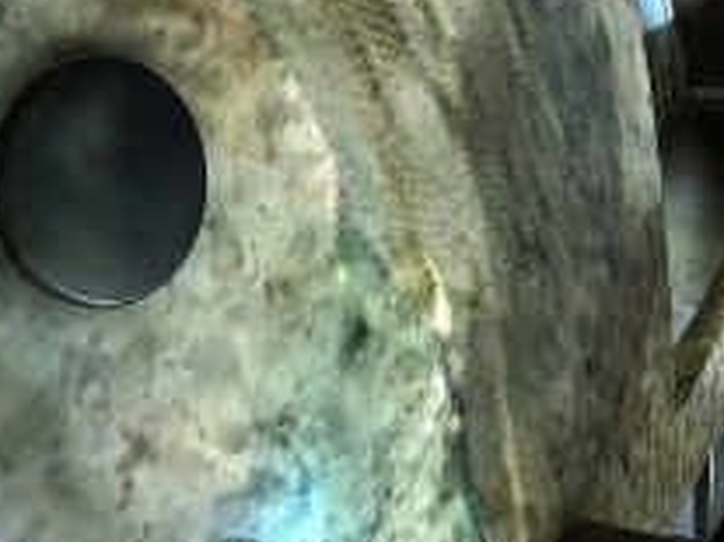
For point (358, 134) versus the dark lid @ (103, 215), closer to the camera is the dark lid @ (103, 215).
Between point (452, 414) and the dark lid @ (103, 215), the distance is 157mm.
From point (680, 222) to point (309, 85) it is 532mm.
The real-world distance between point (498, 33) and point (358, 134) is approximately 84mm.
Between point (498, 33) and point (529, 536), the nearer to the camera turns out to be point (498, 33).
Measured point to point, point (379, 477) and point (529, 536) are 120mm apart.
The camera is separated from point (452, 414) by 291mm.
